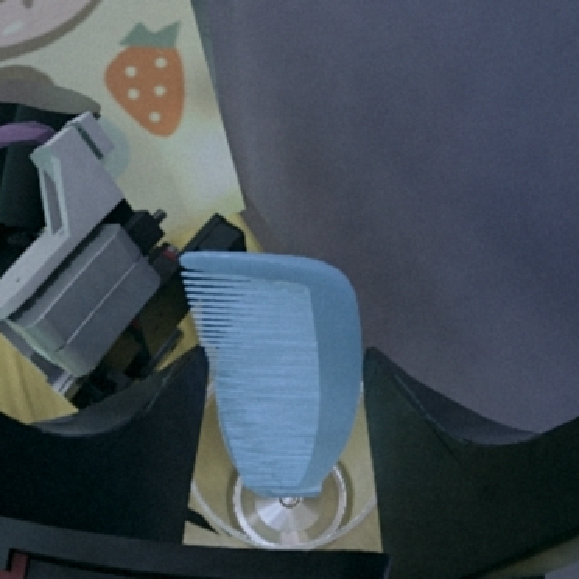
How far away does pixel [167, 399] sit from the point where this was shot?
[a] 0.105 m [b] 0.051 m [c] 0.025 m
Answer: a
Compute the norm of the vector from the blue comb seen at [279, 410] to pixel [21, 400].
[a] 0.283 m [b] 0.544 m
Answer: a
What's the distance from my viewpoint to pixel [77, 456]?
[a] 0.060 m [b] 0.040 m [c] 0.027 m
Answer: a
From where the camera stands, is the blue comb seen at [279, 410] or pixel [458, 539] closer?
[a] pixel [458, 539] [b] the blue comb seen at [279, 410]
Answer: a
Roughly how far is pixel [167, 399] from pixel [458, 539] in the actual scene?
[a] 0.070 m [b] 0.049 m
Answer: a
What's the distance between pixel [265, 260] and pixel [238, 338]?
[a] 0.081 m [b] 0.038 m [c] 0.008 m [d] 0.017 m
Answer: b
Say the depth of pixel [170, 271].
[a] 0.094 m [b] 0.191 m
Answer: b
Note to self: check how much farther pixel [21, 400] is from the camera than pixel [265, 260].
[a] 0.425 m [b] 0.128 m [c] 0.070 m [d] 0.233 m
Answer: d
